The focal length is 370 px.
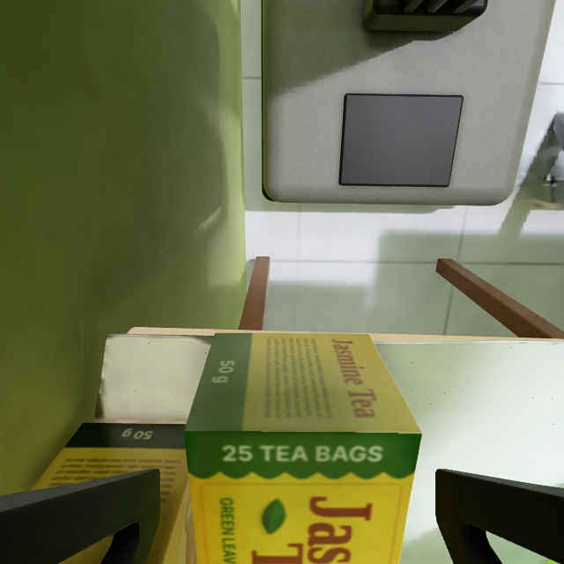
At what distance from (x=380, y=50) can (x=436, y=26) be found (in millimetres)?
86

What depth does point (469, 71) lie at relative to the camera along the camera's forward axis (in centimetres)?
60.9

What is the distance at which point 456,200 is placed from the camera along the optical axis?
0.691 metres

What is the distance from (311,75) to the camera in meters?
0.611

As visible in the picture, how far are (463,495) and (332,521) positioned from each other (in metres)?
0.037

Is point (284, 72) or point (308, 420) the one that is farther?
point (284, 72)

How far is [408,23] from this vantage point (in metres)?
0.552

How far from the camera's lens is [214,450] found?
0.311 ft

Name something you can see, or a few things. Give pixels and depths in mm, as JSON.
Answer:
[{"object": "tea box", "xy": [259, 413], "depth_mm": 99}]

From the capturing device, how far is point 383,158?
0.648 m

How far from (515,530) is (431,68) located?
700 mm

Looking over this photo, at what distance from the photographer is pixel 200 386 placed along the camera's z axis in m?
0.110

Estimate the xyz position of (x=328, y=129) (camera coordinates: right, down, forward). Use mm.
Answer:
(80, -263, 639)

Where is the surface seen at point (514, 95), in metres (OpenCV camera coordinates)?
(0.390, -0.313, 0.621)

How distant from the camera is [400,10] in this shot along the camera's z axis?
20.16 inches

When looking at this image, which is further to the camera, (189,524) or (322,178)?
(322,178)

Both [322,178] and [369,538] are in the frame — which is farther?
[322,178]
